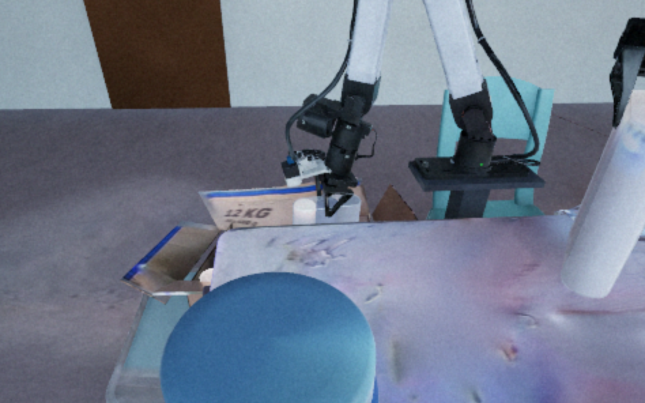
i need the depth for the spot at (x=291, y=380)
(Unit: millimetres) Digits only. 148
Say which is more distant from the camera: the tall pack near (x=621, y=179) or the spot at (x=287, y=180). spot at (x=287, y=180)
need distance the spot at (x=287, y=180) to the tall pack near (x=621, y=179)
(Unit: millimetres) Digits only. 537
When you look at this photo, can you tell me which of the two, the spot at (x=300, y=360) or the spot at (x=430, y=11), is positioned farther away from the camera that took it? spot at (x=430, y=11)
